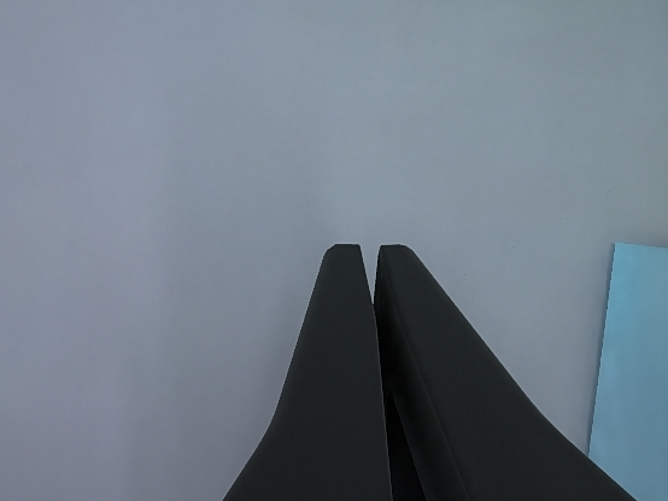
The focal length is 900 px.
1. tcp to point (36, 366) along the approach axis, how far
3.6 centimetres from the fingertips.
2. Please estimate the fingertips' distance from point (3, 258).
8.9 centimetres, roughly.
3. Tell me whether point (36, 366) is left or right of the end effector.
I'm going with left.
